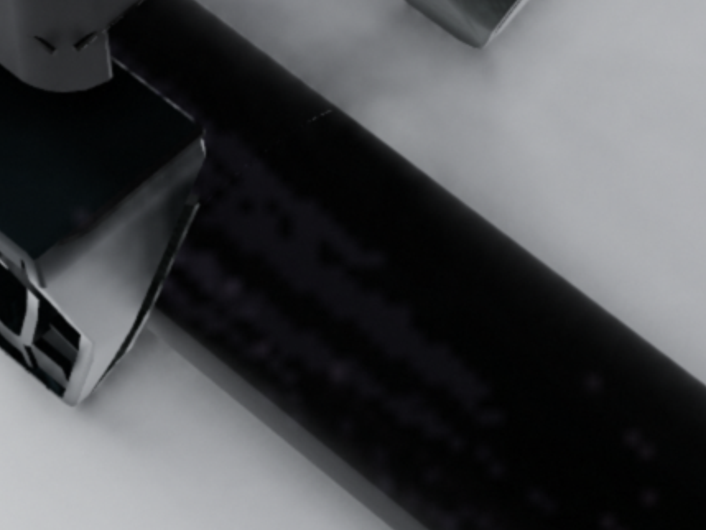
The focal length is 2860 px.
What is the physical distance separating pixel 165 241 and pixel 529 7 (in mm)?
100

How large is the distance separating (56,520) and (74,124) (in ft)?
0.253

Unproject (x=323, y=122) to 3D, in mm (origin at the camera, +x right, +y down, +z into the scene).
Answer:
(-3, -17, 334)

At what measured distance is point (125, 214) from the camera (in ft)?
0.819

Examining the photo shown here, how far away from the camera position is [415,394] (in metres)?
0.312

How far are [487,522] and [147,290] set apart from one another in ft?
0.151

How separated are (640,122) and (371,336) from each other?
0.178 feet

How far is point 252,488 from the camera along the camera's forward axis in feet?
1.047

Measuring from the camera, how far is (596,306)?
32.3 centimetres

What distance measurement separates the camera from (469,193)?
343mm

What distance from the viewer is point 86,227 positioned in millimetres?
245

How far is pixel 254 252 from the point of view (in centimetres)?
32.1

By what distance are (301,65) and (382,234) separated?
1.50 inches

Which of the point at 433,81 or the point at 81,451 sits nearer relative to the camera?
the point at 81,451

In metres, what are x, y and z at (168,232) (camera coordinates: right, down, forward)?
(-0.017, -0.003, 0.271)

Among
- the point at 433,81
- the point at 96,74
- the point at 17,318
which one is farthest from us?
the point at 433,81

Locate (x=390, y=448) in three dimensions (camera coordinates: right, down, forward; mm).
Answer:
(4, 20, 310)

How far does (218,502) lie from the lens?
31.8 centimetres

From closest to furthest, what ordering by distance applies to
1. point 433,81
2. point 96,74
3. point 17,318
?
1. point 96,74
2. point 17,318
3. point 433,81

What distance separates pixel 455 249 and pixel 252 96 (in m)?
0.031

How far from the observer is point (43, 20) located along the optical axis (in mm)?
228
